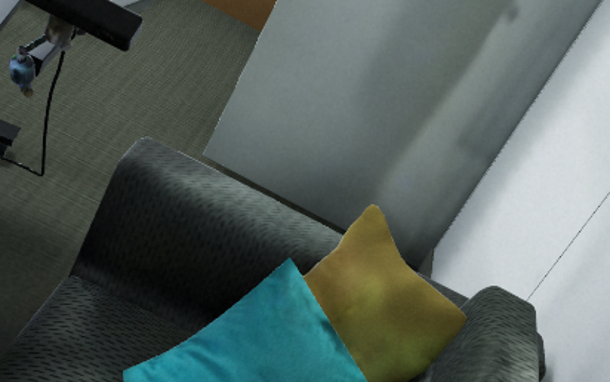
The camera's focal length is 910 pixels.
lens-to-teal pillow at pixel 283,364 distance ... 1.19 m
lens-to-point at 17,250 distance ... 2.12 m
the point at 45,366 depth estimate ... 1.30 m
